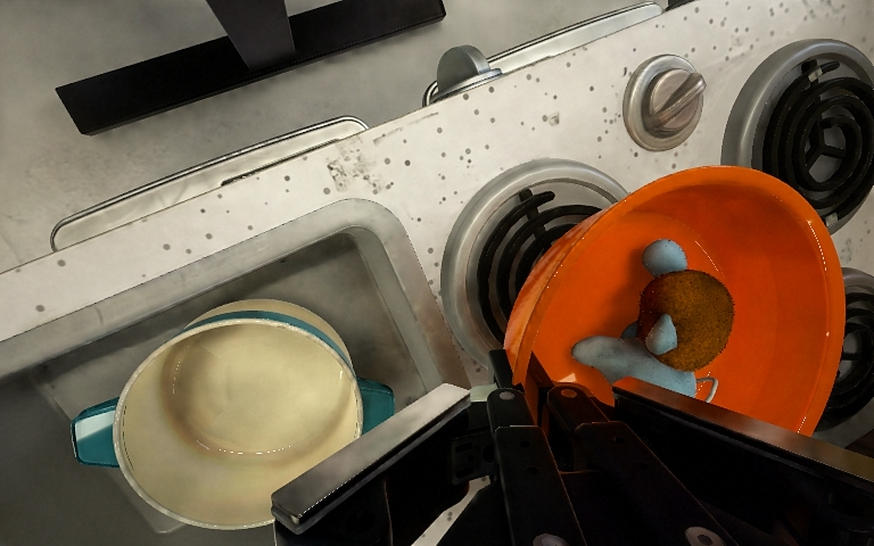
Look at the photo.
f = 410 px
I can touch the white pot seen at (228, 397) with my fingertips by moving 7 in to the left, 2 in down and 4 in forward.
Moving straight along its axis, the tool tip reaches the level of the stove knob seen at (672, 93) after 3 in.
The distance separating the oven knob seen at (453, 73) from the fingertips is 8 in.
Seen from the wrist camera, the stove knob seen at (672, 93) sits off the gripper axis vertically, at 5 in up.
